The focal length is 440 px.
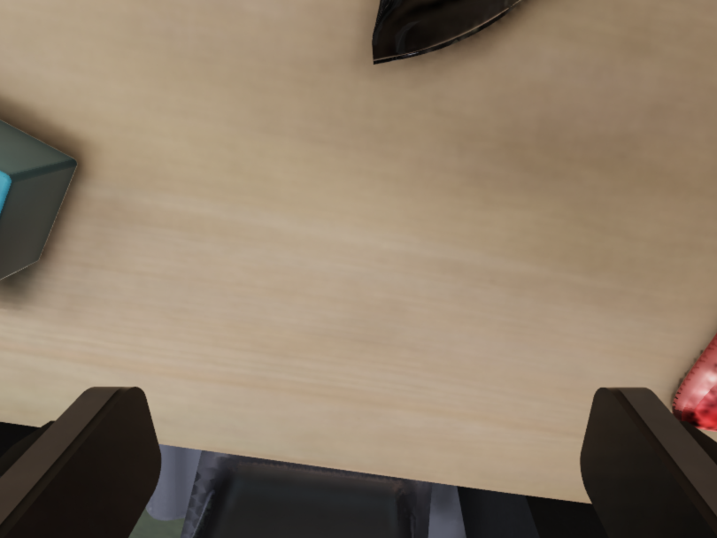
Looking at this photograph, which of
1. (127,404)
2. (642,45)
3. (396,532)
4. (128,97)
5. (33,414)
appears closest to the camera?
(127,404)

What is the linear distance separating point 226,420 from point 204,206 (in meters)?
0.126

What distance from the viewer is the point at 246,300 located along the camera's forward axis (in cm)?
22.5

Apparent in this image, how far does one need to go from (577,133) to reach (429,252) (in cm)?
8.3

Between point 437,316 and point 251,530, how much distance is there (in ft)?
1.010

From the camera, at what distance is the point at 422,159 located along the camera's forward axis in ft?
0.631

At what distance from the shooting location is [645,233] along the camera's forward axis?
19.9cm

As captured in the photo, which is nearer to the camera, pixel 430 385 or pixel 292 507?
pixel 430 385

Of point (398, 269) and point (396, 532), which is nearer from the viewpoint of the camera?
point (398, 269)

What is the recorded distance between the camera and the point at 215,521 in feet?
1.335

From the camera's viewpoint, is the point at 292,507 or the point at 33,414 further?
the point at 292,507

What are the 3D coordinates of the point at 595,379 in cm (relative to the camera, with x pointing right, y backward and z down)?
(13.0, -23.3, 6.0)

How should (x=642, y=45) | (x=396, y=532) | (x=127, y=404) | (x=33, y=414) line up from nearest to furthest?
1. (x=127, y=404)
2. (x=642, y=45)
3. (x=33, y=414)
4. (x=396, y=532)

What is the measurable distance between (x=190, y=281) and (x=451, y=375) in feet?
0.472

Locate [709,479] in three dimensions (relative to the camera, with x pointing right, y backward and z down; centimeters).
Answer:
(4.3, -5.2, 2.6)

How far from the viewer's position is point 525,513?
36.4 centimetres

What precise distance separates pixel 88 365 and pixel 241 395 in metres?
0.082

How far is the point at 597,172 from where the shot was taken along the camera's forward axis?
7.47 inches

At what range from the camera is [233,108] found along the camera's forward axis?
0.189 meters

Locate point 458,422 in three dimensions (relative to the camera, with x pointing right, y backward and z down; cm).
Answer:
(5.8, -24.9, 8.8)

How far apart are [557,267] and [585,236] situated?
0.064 feet

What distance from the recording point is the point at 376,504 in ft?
1.443

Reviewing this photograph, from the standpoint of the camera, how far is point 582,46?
171mm
